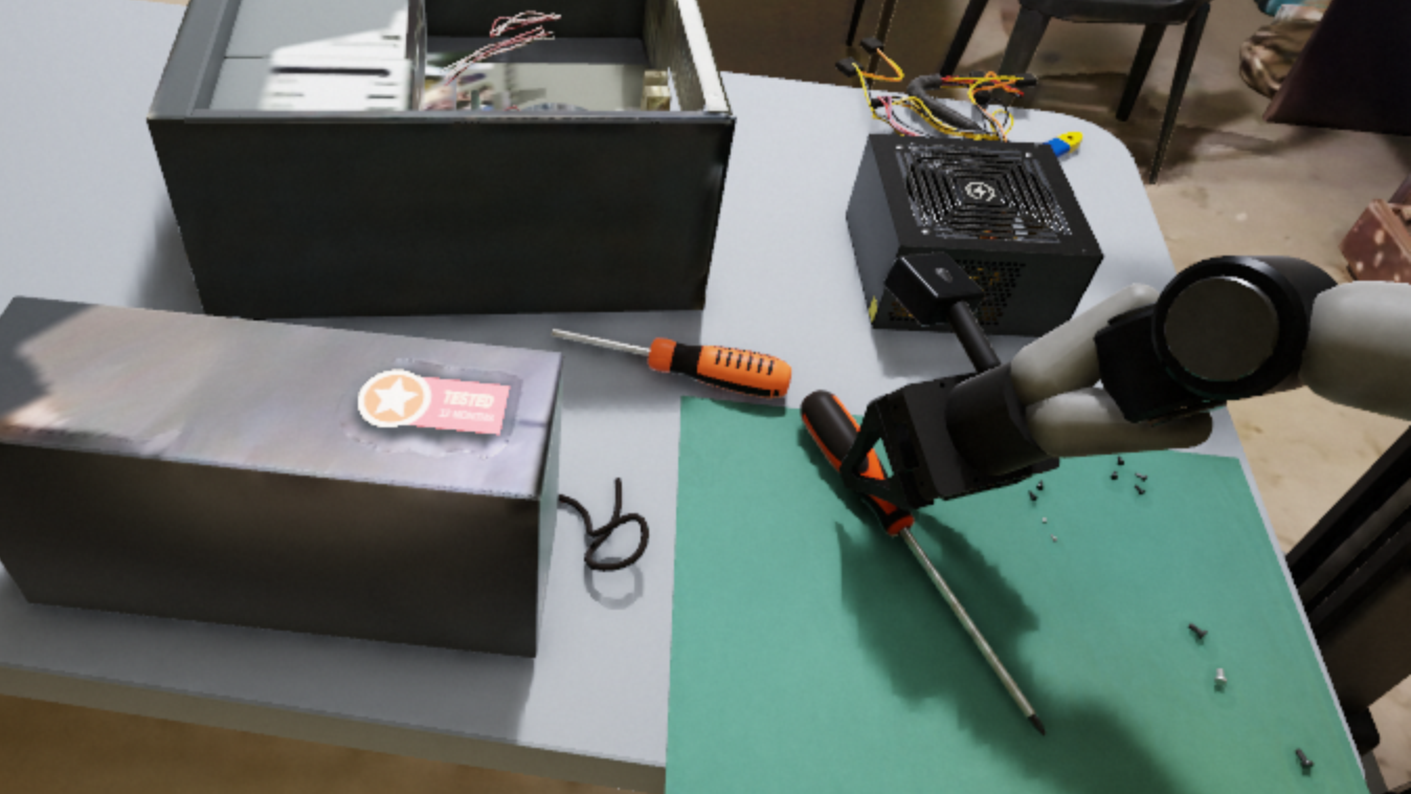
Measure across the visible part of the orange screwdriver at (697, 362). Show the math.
Real size ≈ 17.9 cm
Edges: (551, 333), (790, 381)
Apparent size = sqrt((790 - 551)^2 + (381 - 333)^2) = 244 px
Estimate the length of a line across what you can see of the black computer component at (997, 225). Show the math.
Real size ≈ 18.1 cm
Edges: (850, 229), (1090, 224)
Apparent size = sqrt((1090 - 850)^2 + (229 - 224)^2) = 240 px
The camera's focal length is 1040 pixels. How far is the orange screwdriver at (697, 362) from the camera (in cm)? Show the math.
Depth = focal length * real size / apparent size = 1040 * 17.9 / 244 = 76.3 cm
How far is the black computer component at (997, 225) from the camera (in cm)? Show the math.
Depth = focal length * real size / apparent size = 1040 * 18.1 / 240 = 78.4 cm
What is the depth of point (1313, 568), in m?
1.015
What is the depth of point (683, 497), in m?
0.690
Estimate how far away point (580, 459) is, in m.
0.709
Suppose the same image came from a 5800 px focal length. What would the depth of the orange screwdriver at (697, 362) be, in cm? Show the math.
Depth = focal length * real size / apparent size = 5800 * 17.9 / 244 = 425.5 cm
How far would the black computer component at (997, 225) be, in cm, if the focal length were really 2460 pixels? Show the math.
Depth = focal length * real size / apparent size = 2460 * 18.1 / 240 = 185.5 cm
